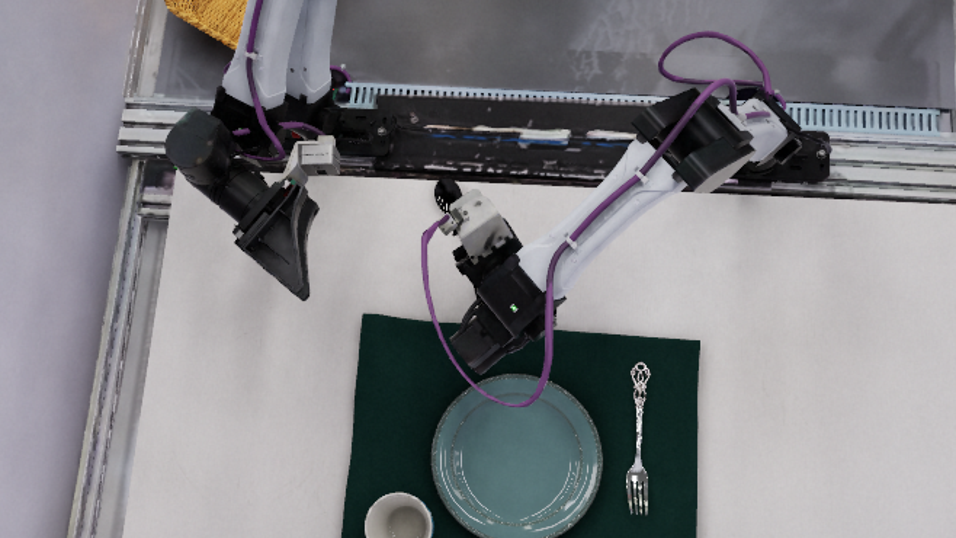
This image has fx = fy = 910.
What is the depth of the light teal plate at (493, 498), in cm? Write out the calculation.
Actual size: about 22.3 cm
Opposite edges: (431, 471), (602, 458)
Apparent size = sqrt((602 - 431)^2 + (471 - 458)^2) = 171 px
Depth = focal length * actual size / apparent size = 910 * 22.3 / 171 = 118.7 cm
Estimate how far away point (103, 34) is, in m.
1.31
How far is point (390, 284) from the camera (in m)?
1.28
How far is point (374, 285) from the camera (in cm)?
127.8
